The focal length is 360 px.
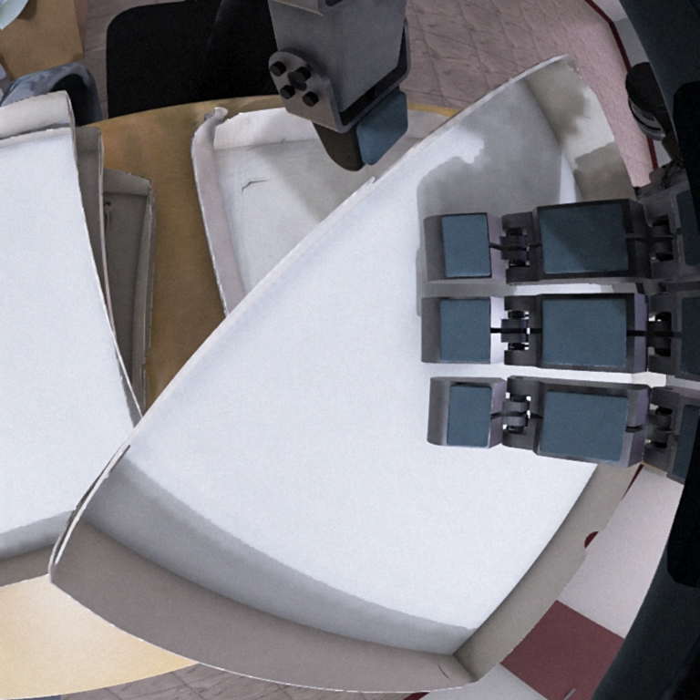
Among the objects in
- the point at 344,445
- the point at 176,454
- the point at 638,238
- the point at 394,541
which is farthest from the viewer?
the point at 394,541

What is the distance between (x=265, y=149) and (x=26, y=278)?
279mm

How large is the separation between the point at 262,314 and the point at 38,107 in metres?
0.250

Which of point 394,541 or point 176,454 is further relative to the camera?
point 394,541

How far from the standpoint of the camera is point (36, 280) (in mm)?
195

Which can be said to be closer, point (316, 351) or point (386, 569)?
point (316, 351)

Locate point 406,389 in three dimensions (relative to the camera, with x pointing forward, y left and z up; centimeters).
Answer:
(16.2, -2.6, -1.8)

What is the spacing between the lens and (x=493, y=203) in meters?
0.170

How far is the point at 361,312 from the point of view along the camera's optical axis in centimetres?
14.5

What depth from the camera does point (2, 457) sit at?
18.9 cm

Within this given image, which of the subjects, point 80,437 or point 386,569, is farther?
point 80,437

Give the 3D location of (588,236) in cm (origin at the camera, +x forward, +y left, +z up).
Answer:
(9.7, -7.8, 3.7)

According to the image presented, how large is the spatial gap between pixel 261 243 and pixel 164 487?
30.5 cm

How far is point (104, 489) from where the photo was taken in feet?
0.354

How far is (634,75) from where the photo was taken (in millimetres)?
252

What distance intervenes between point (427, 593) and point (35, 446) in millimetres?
314

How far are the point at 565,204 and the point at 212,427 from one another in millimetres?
148

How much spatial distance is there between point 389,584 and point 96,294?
279 millimetres

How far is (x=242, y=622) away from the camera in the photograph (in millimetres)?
130

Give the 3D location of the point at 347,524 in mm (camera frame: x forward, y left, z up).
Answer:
(160, 1, -83)

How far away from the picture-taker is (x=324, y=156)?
391 mm

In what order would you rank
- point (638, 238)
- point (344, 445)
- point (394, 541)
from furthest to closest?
point (394, 541)
point (344, 445)
point (638, 238)

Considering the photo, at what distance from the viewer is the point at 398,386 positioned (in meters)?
0.160
